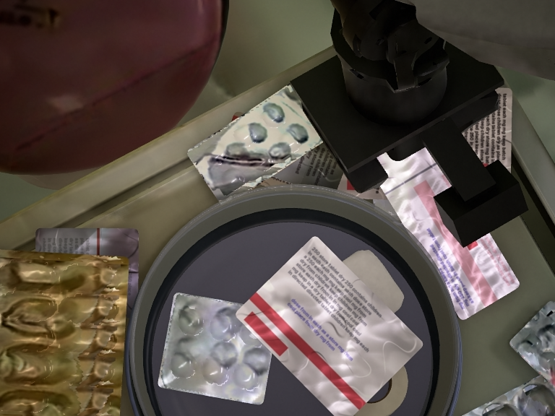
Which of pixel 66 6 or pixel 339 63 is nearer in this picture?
pixel 339 63

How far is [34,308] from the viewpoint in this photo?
4.285 ft

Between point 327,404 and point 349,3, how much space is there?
28.7 cm

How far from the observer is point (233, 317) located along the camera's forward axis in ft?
4.307

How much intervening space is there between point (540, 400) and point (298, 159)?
0.205 m

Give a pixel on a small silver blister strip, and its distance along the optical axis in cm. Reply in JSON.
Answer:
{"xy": [212, 350], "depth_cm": 130.9}

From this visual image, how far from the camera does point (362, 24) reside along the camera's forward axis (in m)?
1.092

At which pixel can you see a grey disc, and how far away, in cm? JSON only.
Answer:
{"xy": [194, 255], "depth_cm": 132.0}

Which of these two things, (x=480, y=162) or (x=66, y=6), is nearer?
(x=480, y=162)

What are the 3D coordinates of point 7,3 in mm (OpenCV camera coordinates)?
(-228, -173, 1849)

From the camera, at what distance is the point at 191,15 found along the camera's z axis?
6.088ft

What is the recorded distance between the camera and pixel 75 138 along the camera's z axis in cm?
183.6

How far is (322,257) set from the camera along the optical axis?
51.22 inches

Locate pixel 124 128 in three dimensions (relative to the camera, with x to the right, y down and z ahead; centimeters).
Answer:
(-12.8, -6.7, 183.9)

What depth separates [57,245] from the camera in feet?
4.322

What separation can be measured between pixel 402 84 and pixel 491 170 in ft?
0.302

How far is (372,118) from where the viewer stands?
4.007ft

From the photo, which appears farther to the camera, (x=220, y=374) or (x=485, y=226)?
(x=220, y=374)

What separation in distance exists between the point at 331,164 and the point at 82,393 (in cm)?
20.3
